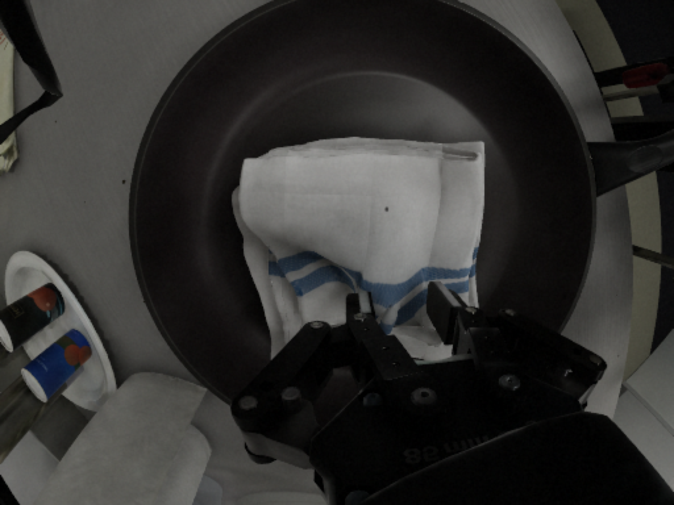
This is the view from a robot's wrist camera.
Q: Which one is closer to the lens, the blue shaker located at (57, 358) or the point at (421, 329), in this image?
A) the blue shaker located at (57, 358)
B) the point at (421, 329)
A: B)
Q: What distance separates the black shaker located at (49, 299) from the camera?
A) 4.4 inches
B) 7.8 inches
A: B)
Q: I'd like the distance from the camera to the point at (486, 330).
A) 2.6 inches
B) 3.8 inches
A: B)
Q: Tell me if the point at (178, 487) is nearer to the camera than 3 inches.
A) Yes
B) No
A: B)
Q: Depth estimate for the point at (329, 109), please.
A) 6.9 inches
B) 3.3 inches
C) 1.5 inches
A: A)
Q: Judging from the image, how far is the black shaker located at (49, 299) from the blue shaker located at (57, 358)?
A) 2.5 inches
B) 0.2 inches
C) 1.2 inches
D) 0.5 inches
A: A)
